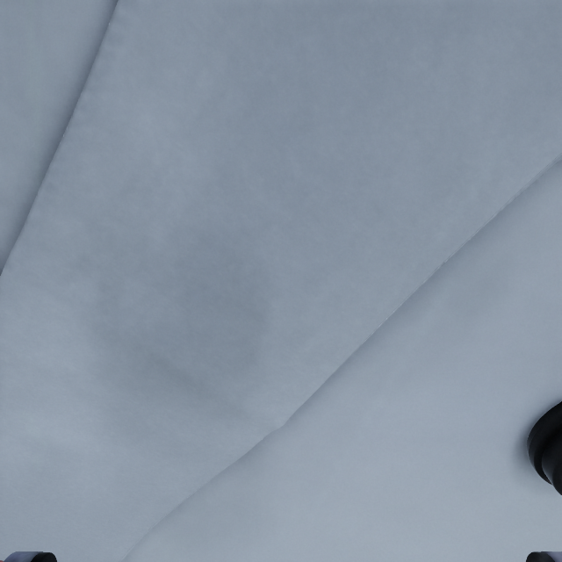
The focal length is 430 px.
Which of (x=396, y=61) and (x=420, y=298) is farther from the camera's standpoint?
(x=420, y=298)

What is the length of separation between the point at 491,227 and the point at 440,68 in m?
0.061

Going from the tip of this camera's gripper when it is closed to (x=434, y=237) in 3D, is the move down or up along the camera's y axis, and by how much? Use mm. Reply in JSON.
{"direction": "up", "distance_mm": 67}

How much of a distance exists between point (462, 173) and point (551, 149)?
2.7 cm

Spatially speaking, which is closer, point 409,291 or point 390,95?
point 390,95

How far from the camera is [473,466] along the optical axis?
9.23 inches

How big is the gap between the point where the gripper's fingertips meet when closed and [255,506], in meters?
0.189

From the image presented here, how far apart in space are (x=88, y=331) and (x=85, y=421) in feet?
0.195

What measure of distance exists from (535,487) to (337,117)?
0.242 m

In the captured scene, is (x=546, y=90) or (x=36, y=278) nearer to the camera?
(x=546, y=90)

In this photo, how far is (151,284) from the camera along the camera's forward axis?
16.2 cm

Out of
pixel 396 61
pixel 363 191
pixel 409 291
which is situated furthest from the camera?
pixel 409 291

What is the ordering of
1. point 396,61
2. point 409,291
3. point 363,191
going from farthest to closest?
point 409,291 → point 363,191 → point 396,61

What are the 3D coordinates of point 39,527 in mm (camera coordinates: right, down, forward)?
(-149, 153, 266)

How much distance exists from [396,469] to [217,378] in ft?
0.401

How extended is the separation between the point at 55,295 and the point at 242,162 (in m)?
0.088

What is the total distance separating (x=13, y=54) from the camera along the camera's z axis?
0.123 meters

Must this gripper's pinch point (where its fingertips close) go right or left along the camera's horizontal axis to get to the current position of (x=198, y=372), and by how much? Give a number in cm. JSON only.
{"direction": "left", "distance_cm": 3.7}

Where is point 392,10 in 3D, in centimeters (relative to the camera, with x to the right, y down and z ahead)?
(2.9, -7.0, 11.1)

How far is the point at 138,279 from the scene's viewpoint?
0.161 m

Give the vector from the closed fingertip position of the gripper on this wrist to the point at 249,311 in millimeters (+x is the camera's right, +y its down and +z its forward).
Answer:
(-14, -40, 73)

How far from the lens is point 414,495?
9.90 inches

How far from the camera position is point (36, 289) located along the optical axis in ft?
0.523

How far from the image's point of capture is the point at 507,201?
14.2cm

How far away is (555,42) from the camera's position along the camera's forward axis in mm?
115

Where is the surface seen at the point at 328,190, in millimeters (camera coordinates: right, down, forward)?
(15, -29, 139)

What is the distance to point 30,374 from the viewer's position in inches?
7.28
